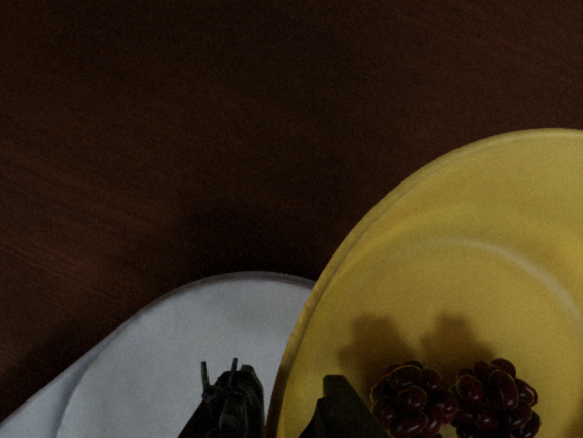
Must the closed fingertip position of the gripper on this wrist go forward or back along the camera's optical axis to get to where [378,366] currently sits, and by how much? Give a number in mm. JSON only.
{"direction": "forward", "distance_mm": 38}

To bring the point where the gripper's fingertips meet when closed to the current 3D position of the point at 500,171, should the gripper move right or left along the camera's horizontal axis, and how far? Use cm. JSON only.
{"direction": "right", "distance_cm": 4.5}

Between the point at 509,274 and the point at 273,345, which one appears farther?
the point at 273,345

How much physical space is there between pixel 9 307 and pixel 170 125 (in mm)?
108

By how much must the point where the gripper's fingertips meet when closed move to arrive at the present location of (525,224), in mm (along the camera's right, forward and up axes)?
(61, 41, 30)

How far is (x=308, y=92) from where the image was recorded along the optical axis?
0.877 feet

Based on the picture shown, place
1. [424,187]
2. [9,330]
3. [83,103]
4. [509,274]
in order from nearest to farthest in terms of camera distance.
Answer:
[424,187], [509,274], [9,330], [83,103]

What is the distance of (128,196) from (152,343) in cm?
7.9

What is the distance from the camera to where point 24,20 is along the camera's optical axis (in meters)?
0.273

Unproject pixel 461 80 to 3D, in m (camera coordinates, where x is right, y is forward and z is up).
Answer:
(0.084, 0.269, 0.069)

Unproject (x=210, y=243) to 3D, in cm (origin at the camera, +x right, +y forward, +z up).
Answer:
(-3.7, 25.2, -1.1)

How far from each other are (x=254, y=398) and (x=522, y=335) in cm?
9.9

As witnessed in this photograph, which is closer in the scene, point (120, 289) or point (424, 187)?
point (424, 187)

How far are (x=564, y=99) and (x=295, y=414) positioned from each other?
8.75 inches

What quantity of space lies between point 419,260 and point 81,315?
0.168 meters

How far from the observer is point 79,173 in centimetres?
25.8

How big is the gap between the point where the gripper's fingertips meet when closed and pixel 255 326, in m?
0.114

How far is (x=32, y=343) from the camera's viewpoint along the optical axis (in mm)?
243

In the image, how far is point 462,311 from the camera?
0.140 meters

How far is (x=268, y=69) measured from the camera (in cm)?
27.0

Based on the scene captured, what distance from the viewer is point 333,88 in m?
0.268

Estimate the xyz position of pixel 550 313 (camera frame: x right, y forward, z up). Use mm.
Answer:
(70, 147, -26)

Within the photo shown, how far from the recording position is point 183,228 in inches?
9.99

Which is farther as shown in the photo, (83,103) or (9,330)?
(83,103)

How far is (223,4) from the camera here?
0.906 feet

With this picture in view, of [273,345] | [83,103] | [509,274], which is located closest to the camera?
[509,274]

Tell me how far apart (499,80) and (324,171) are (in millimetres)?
100
